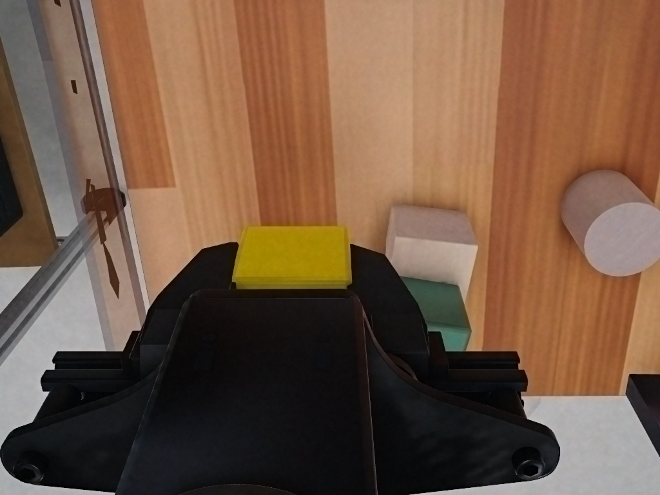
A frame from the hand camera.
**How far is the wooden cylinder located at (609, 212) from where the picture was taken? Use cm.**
about 21.7cm

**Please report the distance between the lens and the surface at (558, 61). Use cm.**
about 22.4cm

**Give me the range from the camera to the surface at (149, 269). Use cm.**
about 26.9cm

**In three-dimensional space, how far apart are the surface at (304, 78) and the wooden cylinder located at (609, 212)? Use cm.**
about 11.2cm

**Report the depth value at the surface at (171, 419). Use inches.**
about 3.1in

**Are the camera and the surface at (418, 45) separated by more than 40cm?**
no

